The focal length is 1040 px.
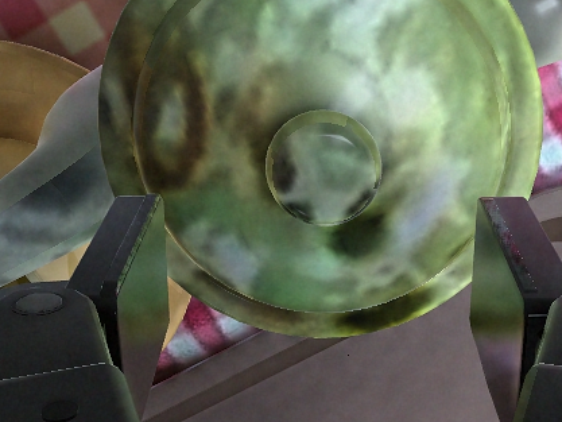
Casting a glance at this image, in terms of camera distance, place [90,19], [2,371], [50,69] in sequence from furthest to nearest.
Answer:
[90,19] → [50,69] → [2,371]

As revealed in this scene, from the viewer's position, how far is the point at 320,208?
197 millimetres

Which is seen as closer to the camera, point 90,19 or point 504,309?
point 504,309

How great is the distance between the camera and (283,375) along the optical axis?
44.2 centimetres

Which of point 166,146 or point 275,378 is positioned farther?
point 275,378

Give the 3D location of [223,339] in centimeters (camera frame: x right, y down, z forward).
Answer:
(-2.4, 5.3, 42.9)

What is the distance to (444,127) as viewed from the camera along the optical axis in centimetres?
20.8

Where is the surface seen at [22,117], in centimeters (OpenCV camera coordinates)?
(-9.9, -3.6, 40.2)

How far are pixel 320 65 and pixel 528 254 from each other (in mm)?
83

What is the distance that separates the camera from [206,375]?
1.404 ft

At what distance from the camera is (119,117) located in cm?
22.1

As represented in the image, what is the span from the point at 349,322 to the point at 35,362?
143mm

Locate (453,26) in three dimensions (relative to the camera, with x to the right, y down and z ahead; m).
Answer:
(0.034, -0.037, 0.205)

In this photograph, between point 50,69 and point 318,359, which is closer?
point 50,69

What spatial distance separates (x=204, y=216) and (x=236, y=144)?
18mm

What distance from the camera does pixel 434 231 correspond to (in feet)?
0.712

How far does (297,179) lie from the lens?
19.5cm

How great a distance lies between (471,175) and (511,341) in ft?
0.303

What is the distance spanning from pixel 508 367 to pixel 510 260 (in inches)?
0.52

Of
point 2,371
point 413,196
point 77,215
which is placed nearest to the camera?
point 2,371

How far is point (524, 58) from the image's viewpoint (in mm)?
216

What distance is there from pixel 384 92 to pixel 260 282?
5.0 centimetres

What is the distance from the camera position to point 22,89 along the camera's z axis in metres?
0.392
